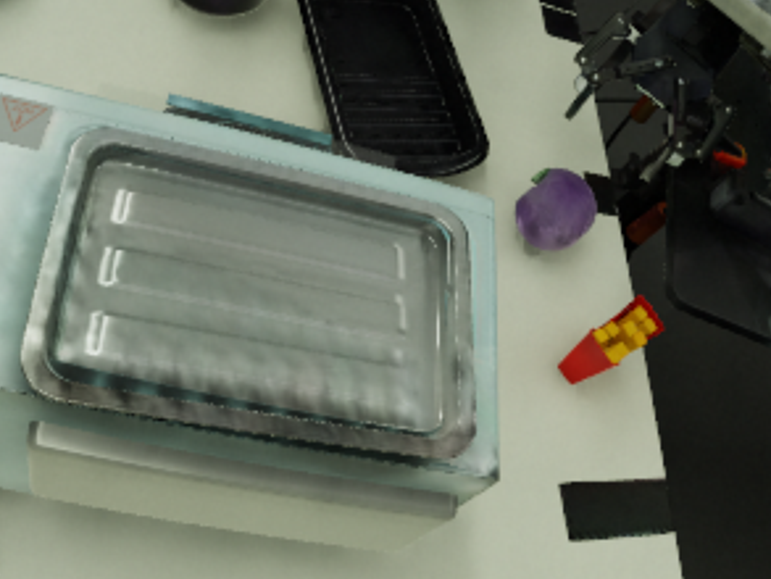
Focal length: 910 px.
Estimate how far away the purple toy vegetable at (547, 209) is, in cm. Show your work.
Actual size ≈ 7.6 cm
Endpoints: (515, 209), (597, 209)
Size in pixels = 597 - 515 = 82 px
Distance from the camera = focal length * actual size / size in pixels = 910 * 7.6 / 82 = 84.3 cm
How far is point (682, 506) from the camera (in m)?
1.785
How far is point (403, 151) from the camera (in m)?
0.806
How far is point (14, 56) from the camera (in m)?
0.661
